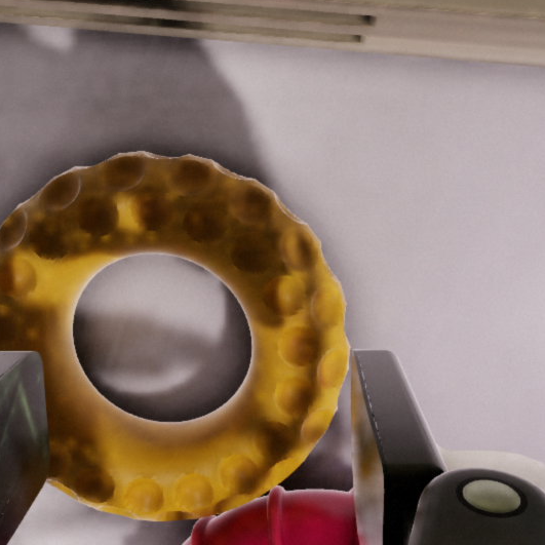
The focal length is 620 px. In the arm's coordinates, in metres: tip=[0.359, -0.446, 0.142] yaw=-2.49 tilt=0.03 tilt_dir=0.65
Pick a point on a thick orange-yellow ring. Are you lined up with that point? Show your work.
Thick orange-yellow ring: at (246, 226)
Where the gripper would land: (241, 308)
Gap right in the picture: about 0.005 m
Gap up in the picture: about 0.024 m
Picture right, in the arm's axes = (cos(yaw), sin(yaw)) = (cos(-2.49), sin(-2.49)) = (-0.795, -0.606)
Picture up, in the arm's axes = (-sin(yaw), cos(yaw)) = (0.606, -0.795)
Move = gap right * picture right + gap up * picture up = 0.005 * (-0.795, -0.606) + 0.024 * (0.606, -0.795) = (0.011, -0.022) m
New position = tip + move = (0.359, -0.446) + (0.011, -0.022) = (0.370, -0.468) m
Distance to move = sqrt(0.011^2 + (-0.022)^2) = 0.025 m
Lined up (within 0.02 m)? 0.025 >= 0.02, so no
